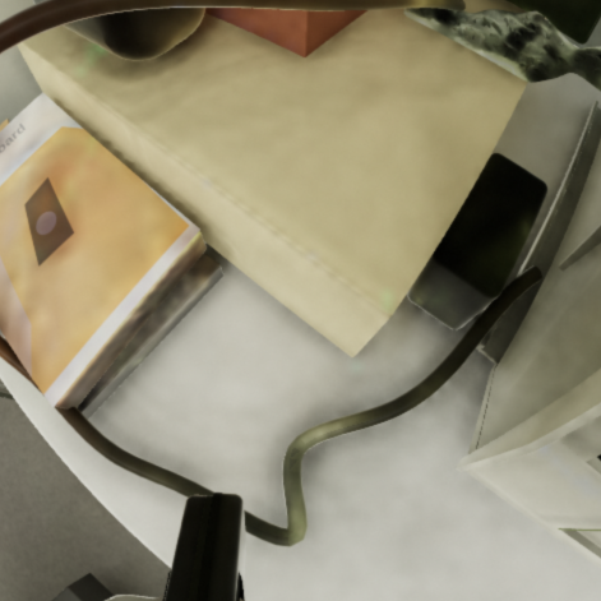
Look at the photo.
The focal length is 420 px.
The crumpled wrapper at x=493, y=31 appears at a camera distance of 14 cm.
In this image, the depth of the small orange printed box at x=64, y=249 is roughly 14 cm.
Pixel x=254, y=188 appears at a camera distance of 12 cm.
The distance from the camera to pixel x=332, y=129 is 12 cm.
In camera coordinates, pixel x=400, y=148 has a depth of 12 cm.
